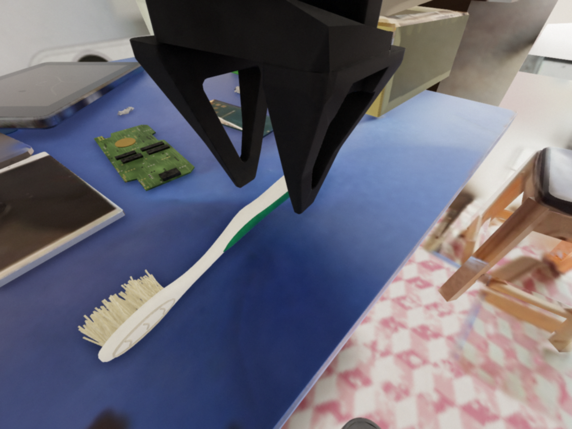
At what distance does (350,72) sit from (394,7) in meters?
0.272

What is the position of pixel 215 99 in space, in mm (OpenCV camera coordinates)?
(-74, -120, 270)

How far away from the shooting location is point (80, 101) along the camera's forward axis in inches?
9.18

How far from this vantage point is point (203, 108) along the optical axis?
0.110 meters

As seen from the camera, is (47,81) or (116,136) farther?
(47,81)

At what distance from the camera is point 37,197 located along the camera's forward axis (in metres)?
0.152

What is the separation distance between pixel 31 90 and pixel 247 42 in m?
0.302

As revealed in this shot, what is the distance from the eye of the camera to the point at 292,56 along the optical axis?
64 millimetres

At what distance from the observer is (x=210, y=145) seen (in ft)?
0.405

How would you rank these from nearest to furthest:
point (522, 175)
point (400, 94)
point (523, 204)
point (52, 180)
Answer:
1. point (52, 180)
2. point (400, 94)
3. point (523, 204)
4. point (522, 175)

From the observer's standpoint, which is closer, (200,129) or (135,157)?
(200,129)

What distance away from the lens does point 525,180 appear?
0.910 meters

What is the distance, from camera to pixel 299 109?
7.2 cm

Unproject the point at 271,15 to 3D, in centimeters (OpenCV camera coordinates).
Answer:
(-0.4, -5.0, 6.4)

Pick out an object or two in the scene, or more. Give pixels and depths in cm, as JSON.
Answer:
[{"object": "black tablet", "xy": [75, 87], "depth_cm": 25.6}, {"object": "stool", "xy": [537, 187], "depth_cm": 72.1}, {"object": "green circuit board", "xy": [148, 158], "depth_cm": 18.7}]

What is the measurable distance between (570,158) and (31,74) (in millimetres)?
1305

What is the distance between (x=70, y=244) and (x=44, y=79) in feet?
0.881

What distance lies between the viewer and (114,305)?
9.2 cm
